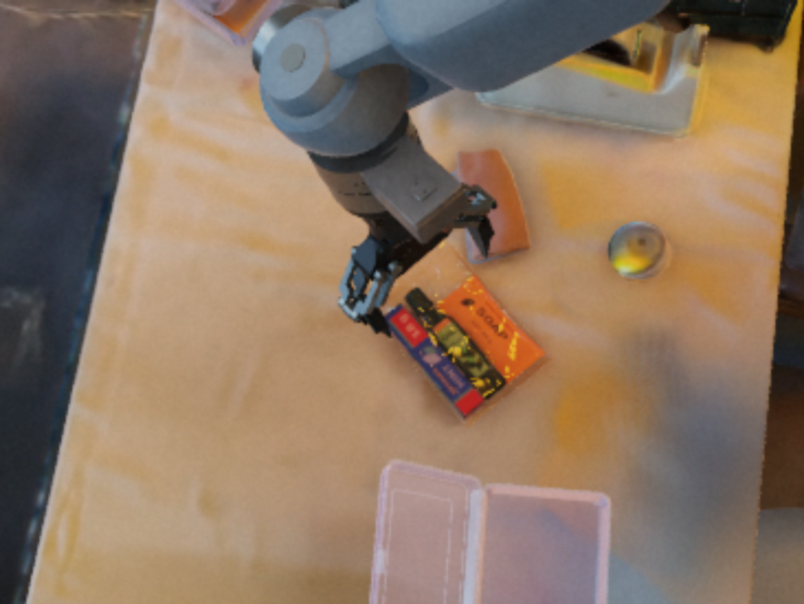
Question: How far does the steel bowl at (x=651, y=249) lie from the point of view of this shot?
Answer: The steel bowl at (x=651, y=249) sits about 1174 mm away.

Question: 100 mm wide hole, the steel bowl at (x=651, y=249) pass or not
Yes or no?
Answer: Yes

